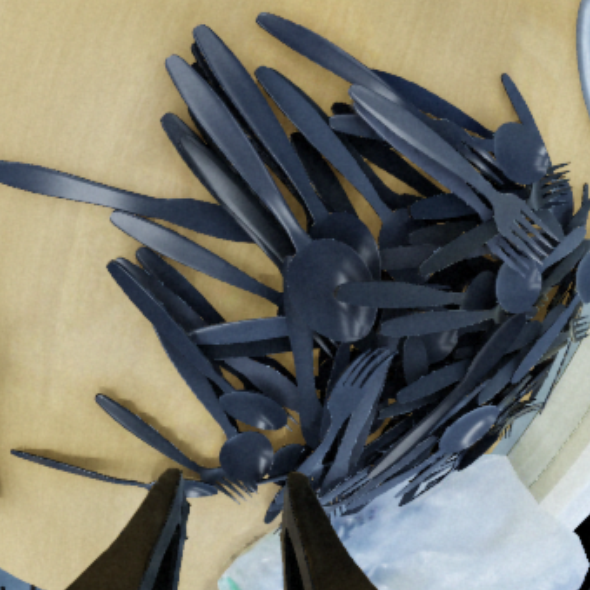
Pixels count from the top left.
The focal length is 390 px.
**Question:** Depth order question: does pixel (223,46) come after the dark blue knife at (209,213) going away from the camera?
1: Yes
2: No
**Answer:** 2

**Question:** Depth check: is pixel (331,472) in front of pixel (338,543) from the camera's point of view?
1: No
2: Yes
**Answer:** 1

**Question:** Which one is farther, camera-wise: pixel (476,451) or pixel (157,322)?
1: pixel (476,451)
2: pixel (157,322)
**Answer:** 1

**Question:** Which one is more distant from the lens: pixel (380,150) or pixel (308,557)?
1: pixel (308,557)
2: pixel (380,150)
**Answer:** 2

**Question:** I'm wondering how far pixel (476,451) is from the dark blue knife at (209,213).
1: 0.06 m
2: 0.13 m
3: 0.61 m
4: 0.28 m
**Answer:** 4

